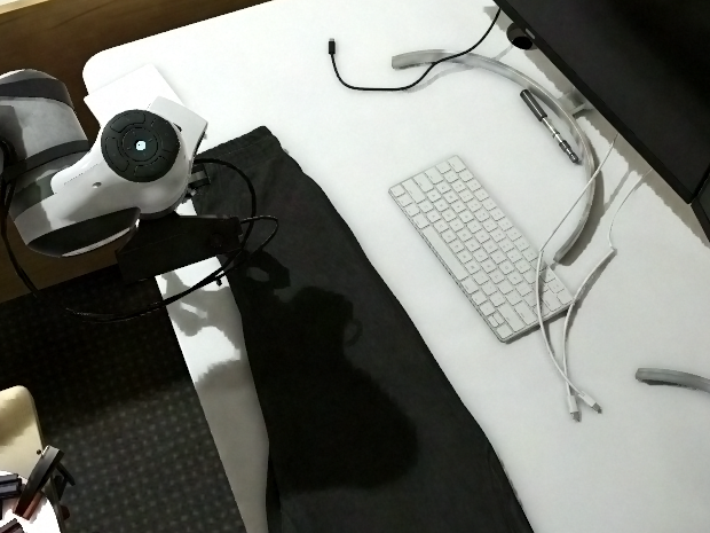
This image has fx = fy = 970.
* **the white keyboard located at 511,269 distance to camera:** 1.27m
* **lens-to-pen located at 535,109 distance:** 1.41m
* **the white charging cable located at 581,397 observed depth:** 1.18m
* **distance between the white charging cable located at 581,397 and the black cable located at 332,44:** 0.66m
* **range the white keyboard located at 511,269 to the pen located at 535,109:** 0.28m
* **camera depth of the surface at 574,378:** 1.20m
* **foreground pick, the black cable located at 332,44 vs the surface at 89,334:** The black cable located at 332,44
